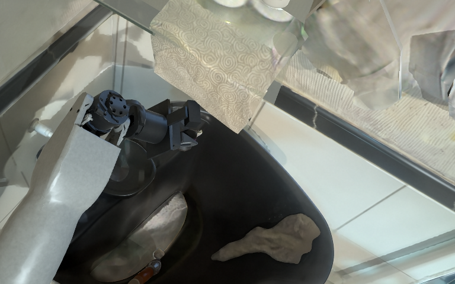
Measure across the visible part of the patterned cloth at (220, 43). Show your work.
True size ≈ 21.5 cm
Endpoints: (165, 5), (273, 80)
Apparent size = sqrt((273 - 165)^2 + (80 - 5)^2) = 131 px
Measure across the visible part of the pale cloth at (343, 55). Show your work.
True size ≈ 16.5 cm
Endpoints: (305, 55), (402, 55)
Apparent size = 402 - 305 = 97 px
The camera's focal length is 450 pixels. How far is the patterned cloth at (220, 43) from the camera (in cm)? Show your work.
Distance from the camera = focal length * true size / apparent size = 450 * 21.5 / 131 = 73.9 cm
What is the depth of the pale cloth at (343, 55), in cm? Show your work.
Distance from the camera = focal length * true size / apparent size = 450 * 16.5 / 97 = 76.5 cm
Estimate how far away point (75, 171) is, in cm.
69.0
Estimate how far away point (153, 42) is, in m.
0.729
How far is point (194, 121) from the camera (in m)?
0.775
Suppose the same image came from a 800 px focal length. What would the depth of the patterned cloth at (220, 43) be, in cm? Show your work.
Distance from the camera = focal length * true size / apparent size = 800 * 21.5 / 131 = 131.3 cm
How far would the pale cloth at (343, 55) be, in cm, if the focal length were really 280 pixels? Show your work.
Distance from the camera = focal length * true size / apparent size = 280 * 16.5 / 97 = 47.6 cm
